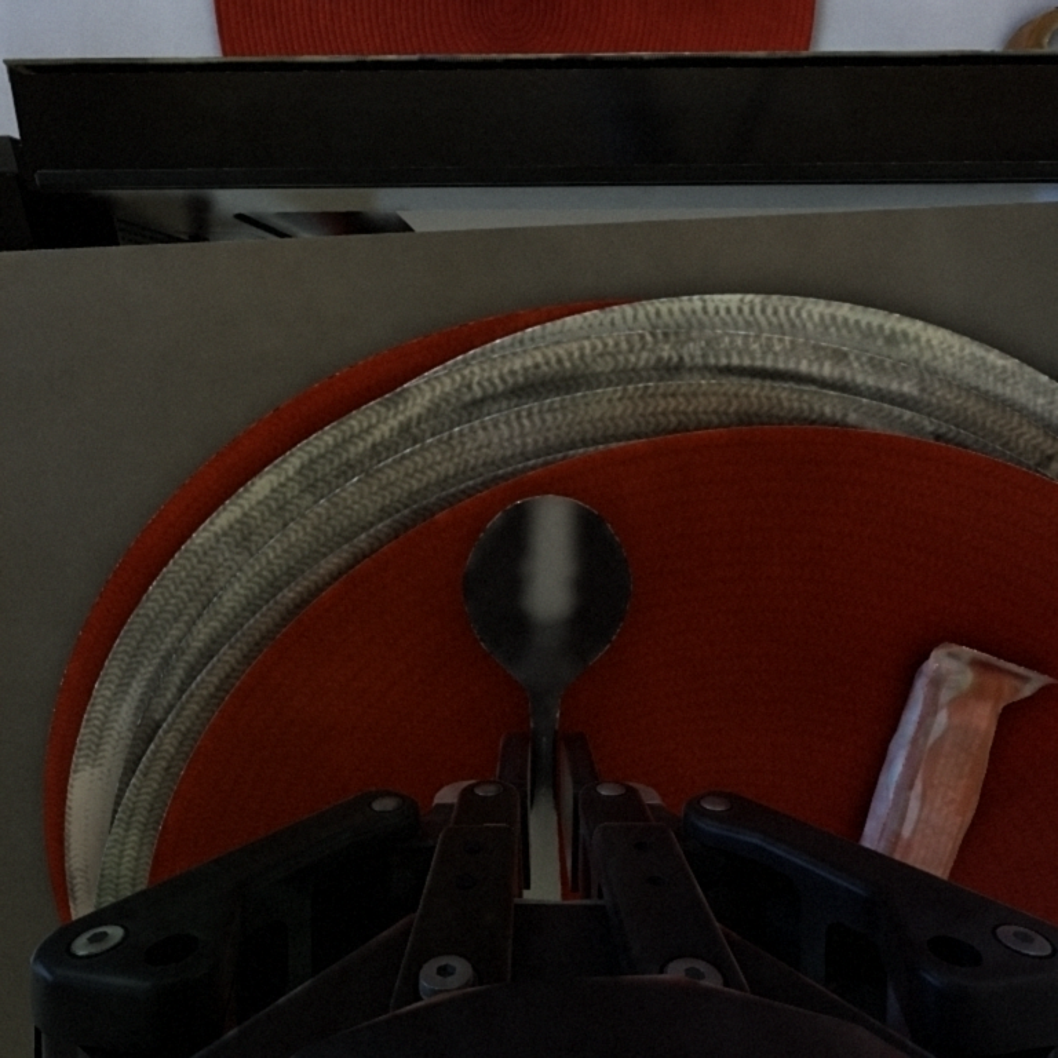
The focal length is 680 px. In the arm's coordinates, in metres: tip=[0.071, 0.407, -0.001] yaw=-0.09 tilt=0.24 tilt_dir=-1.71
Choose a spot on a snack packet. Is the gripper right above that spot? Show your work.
Snack packet: pixel (951, 744)
Spot straight below the gripper: (542, 716)
Error right in the image: about 0.113 m
Error up in the image: about -0.002 m
Image right, in the arm's axes = (cos(yaw), sin(yaw)) = (cos(-0.09), sin(-0.09)) = (0.996, -0.090)
Image up, in the arm's axes = (-sin(yaw), cos(yaw)) = (0.090, 0.996)
Move = error right * image right + error up * image up = 0.113 * (0.996, -0.090) + (-0.002) * (0.090, 0.996) = (0.112, -0.012) m
Target = tip + move = (0.071, 0.407) + (0.112, -0.012) = (0.183, 0.395) m
Length of the move = sqrt(0.112^2 + (-0.012)^2) = 0.113 m
Lined up (within 0.02 m)? 0.113 >= 0.02, so no
